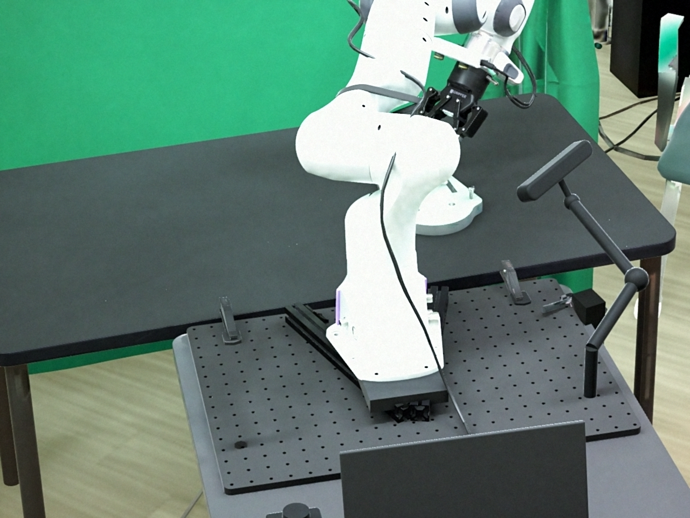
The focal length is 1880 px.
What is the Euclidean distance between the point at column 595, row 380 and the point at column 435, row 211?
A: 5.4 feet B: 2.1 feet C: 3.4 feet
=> B
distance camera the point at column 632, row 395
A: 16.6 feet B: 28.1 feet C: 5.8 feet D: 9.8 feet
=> D
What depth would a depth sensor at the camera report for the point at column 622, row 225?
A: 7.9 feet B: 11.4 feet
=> B
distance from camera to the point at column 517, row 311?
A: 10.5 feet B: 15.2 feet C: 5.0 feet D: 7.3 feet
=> A
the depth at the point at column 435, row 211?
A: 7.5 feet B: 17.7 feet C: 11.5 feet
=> C
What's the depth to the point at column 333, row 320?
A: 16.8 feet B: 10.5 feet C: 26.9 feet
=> B
